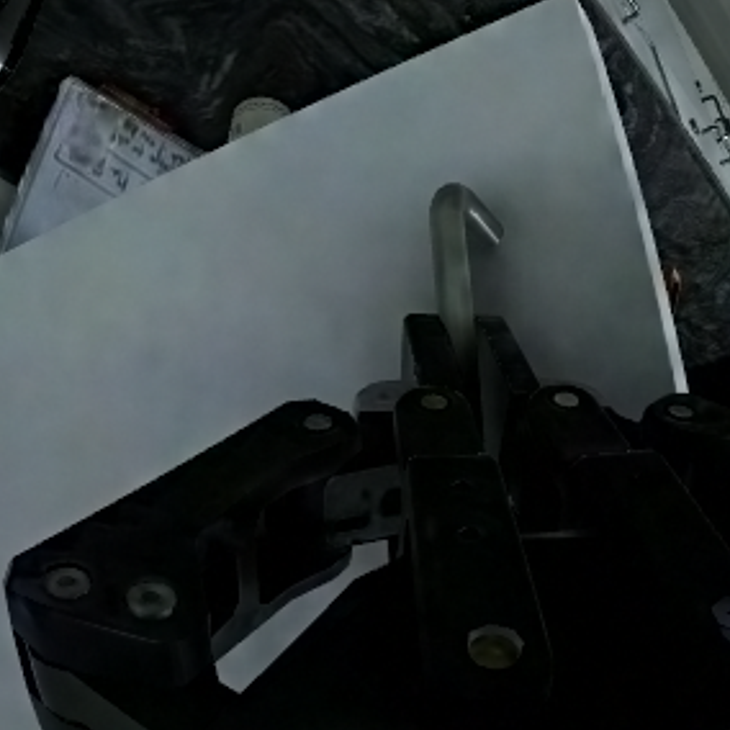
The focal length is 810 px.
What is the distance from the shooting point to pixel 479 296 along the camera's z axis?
0.198m

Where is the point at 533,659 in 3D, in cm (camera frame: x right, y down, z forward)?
(1.6, 2.8, 7.2)

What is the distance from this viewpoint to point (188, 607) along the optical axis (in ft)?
0.270

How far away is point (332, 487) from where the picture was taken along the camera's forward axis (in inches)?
4.67

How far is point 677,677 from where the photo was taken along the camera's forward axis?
7.6 centimetres

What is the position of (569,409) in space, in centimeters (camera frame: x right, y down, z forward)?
(3.2, 0.8, 12.5)

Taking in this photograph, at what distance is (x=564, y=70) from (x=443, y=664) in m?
0.180

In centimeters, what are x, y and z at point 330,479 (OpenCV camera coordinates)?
(-0.5, 1.7, 11.8)

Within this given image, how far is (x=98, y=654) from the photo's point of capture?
80 millimetres

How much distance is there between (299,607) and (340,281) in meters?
0.090

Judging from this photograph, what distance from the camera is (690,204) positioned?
1101mm

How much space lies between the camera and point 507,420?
13.7cm

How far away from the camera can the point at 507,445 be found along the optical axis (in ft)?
0.458

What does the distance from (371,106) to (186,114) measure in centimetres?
72.6

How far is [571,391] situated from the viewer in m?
0.129
